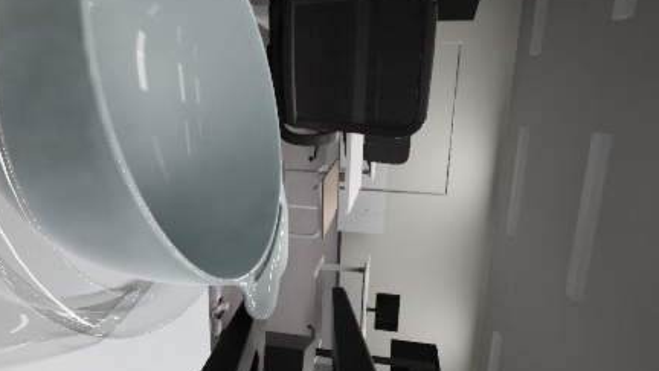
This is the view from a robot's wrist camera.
Question: Which is at less depth: the spot at pixel (247, 75) or the spot at pixel (113, 263)?
Answer: spot at pixel (113, 263)

Question: Compute the depth of the spot at pixel (269, 209) in camera coordinates. Answer in cm. No need to be exact. Digits only.
Answer: 11

Question: Please report the distance between the lens and the spot at pixel (139, 177). Answer in cm. No need to be exact. Digits only.
Answer: 11

